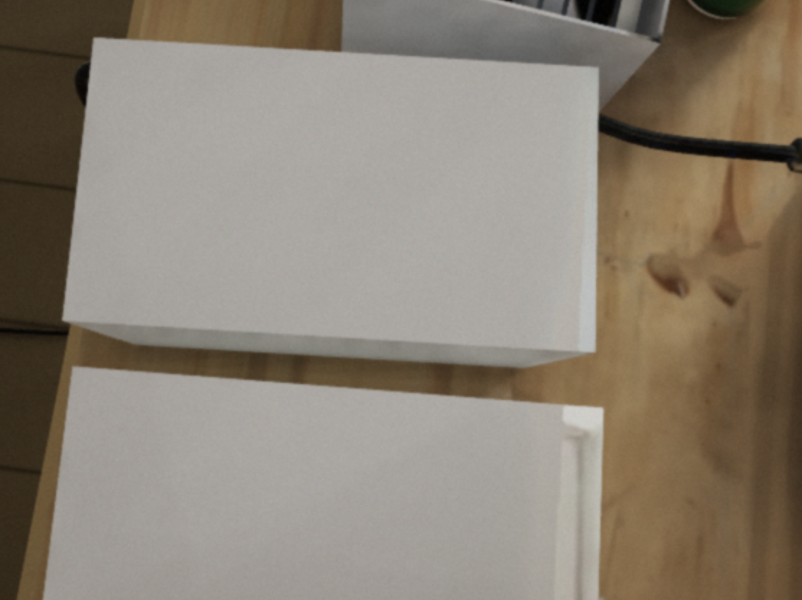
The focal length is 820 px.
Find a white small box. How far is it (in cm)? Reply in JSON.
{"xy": [393, 170], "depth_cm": 26.0}
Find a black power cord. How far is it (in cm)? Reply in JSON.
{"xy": [652, 140], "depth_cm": 30.6}
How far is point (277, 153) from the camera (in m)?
0.261
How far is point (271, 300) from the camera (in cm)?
25.4
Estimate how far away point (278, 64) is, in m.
0.265
